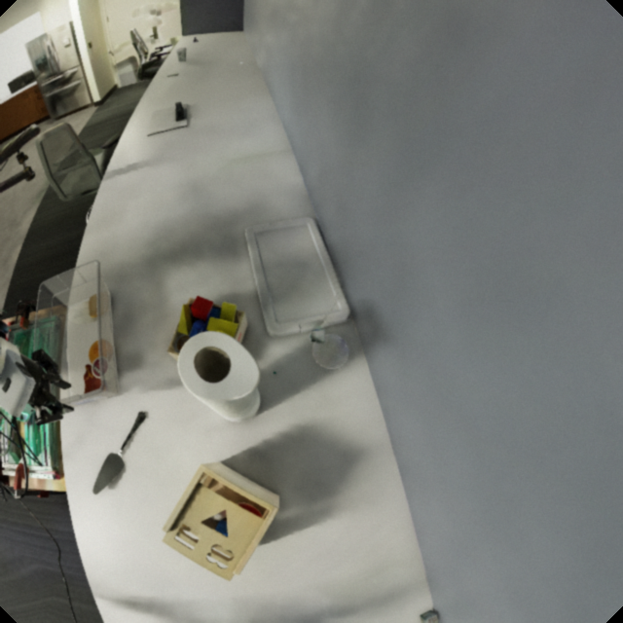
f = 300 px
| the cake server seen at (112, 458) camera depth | 479 mm |
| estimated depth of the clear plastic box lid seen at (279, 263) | 739 mm |
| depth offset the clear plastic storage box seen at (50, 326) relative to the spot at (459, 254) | 231 mm |
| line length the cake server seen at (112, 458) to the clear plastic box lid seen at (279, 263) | 617 mm |
